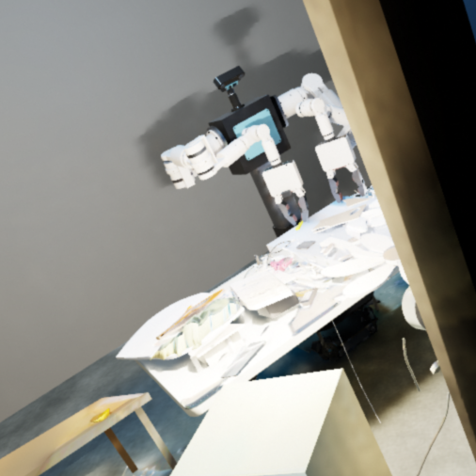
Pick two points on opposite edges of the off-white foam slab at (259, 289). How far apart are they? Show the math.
True size ~ 17.4 cm
Edge pixels: (239, 298), (282, 281)
Size in the image = sqrt((282 - 239)**2 + (298 - 281)**2) = 46 px
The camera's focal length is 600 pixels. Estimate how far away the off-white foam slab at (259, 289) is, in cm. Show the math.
Depth = focal length * true size / size in the image = 600 * 17.4 / 46 = 227.0 cm
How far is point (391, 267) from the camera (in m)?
2.013
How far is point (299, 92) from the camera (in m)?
3.000
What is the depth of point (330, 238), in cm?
245.2
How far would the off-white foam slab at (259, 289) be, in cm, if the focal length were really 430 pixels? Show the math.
Depth = focal length * true size / size in the image = 430 * 17.4 / 46 = 162.7 cm
